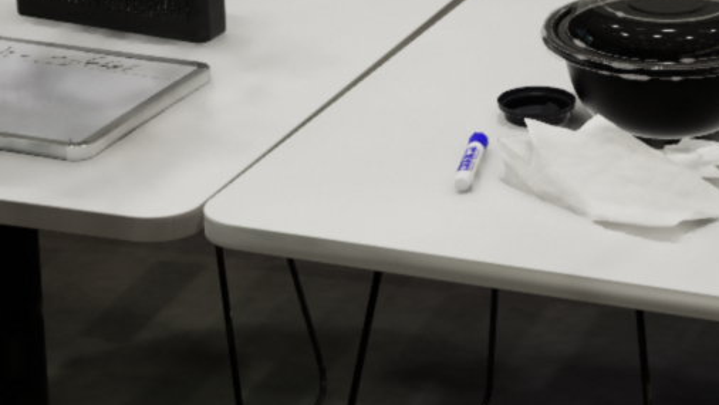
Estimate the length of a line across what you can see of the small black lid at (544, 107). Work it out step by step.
Actual size ≈ 7.7 cm
Opposite edges: (499, 107), (573, 107)
Size in the image = 573 - 499 = 74 px
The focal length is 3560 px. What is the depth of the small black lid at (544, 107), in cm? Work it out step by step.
Depth = focal length × actual size / size in the image = 3560 × 7.7 / 74 = 370.4 cm
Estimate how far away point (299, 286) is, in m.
4.751
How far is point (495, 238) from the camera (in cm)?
339.1
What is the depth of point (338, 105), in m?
3.732
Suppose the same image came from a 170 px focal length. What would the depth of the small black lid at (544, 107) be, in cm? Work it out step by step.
Depth = focal length × actual size / size in the image = 170 × 7.7 / 74 = 17.7 cm
